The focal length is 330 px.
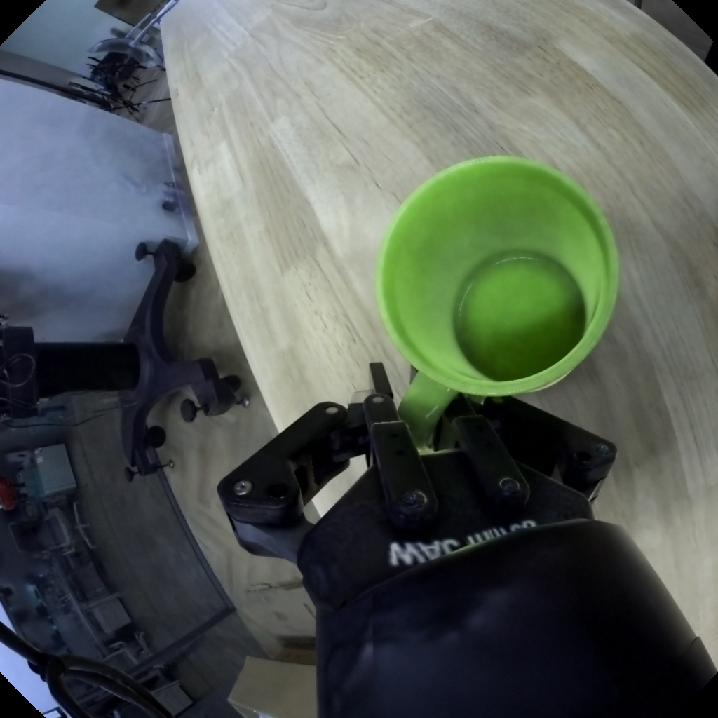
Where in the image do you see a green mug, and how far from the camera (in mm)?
[524, 287], 166 mm

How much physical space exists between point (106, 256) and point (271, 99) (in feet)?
4.208

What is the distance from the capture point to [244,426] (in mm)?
1243

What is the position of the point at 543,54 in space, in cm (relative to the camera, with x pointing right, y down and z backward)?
(14.4, -23.9, -14.7)

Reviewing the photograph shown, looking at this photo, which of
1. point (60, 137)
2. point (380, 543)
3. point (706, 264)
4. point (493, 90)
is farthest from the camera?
point (60, 137)

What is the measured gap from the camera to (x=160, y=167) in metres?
1.329

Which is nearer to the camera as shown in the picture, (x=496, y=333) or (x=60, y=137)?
(x=496, y=333)

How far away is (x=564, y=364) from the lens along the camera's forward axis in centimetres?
8.1

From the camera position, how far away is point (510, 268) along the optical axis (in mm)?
172

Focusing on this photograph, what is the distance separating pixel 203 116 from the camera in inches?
12.47

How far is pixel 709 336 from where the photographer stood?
0.396 ft

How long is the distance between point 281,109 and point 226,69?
0.627 ft

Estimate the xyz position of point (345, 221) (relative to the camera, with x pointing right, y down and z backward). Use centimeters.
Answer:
(-1.0, -10.2, -23.1)

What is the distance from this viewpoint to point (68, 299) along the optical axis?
1.098 m

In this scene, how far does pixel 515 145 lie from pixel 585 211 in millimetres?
136

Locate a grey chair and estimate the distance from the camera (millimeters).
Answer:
(158, 57), 794 millimeters

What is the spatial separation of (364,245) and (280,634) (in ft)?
6.228

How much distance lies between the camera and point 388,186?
214mm

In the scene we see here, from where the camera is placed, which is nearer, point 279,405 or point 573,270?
point 573,270
